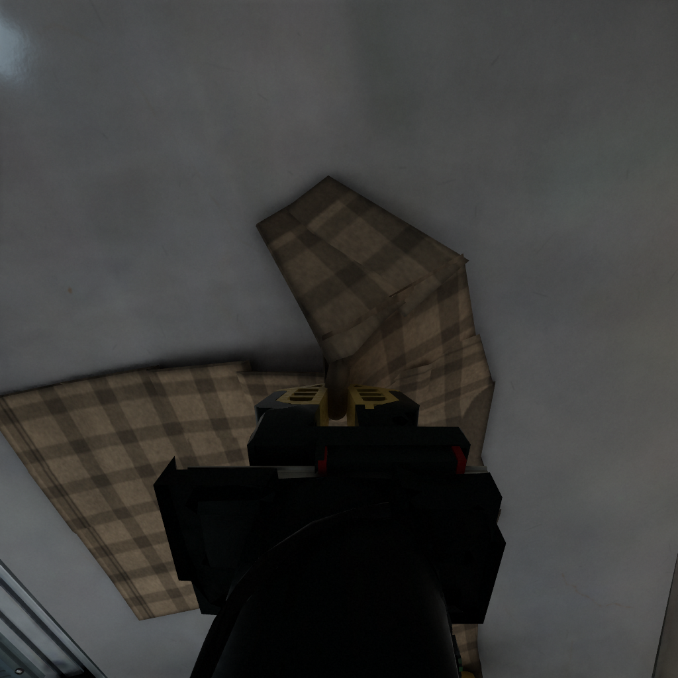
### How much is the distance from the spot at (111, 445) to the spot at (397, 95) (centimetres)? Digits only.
35

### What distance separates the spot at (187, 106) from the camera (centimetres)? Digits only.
20

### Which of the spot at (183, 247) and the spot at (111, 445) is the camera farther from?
spot at (111, 445)

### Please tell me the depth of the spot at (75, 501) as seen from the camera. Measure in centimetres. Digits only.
29

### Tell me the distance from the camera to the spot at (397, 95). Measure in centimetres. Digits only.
21

